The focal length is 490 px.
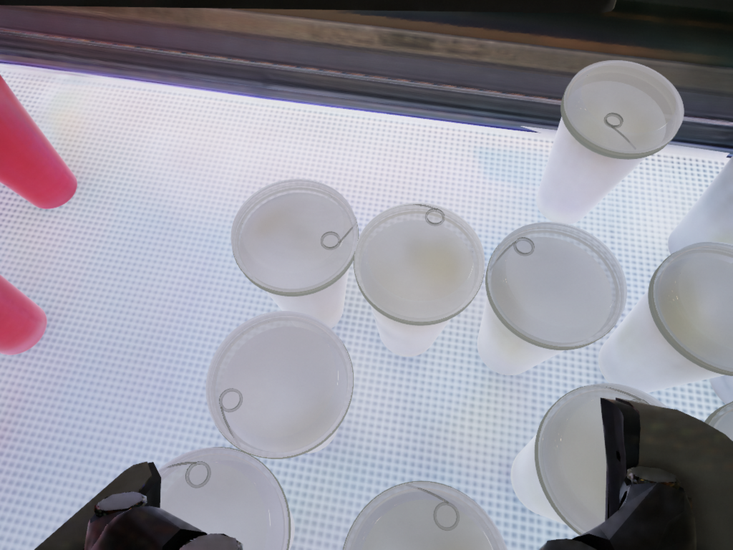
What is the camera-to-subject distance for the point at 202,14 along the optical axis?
0.523m

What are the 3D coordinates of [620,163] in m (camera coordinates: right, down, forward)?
(0.207, -0.091, 0.398)

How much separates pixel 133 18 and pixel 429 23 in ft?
1.072

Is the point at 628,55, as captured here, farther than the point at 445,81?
No

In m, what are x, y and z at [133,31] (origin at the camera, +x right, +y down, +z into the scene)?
(-0.266, -0.278, 0.557)

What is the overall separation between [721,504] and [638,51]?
522 millimetres

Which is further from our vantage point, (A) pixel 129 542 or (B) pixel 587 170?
(B) pixel 587 170

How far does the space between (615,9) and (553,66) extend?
97 millimetres

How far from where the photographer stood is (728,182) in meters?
0.397

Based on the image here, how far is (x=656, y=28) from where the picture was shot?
1.647 feet

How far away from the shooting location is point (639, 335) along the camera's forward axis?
361mm

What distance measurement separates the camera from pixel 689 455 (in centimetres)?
8.6

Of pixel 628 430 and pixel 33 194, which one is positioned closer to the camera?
pixel 628 430

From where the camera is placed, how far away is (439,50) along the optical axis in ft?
1.679

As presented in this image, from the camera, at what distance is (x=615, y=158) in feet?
1.285

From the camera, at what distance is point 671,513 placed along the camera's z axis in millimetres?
68

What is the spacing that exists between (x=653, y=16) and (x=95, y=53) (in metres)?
0.636
